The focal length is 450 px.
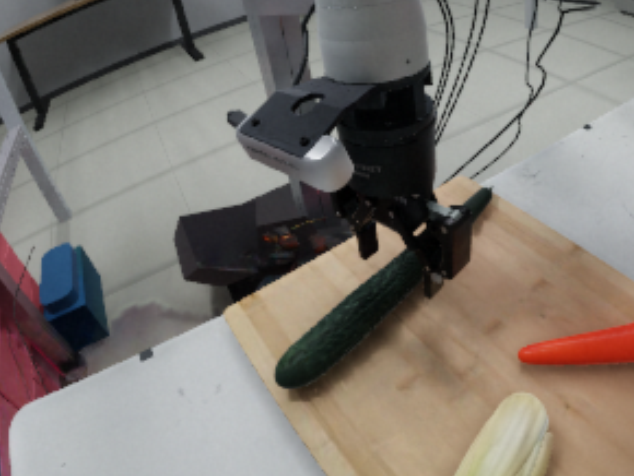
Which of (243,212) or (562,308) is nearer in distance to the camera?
(562,308)

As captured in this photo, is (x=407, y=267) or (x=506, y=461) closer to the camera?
(x=506, y=461)

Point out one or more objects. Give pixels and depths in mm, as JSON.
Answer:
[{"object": "dark green cucumber", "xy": [396, 274], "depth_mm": 423}]

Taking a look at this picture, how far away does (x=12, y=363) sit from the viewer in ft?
2.999

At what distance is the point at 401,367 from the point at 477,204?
8.56 inches

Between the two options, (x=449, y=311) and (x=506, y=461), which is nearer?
(x=506, y=461)

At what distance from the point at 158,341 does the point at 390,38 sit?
3.788 feet

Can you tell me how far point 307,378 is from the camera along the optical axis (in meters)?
0.375

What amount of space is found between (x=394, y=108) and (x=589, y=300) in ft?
0.926

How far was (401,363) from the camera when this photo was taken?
39.4 centimetres

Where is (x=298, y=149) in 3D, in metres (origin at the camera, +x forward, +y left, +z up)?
(0.247, 0.010, 0.049)

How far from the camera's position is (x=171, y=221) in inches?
63.78

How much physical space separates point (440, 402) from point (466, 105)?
1755 millimetres

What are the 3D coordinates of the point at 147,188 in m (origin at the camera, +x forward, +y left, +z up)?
(1.830, 0.724, 0.200)

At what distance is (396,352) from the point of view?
403 mm

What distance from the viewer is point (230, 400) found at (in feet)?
1.373

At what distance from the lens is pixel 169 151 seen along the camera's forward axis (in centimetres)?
204.2

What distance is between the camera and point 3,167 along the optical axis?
1188mm
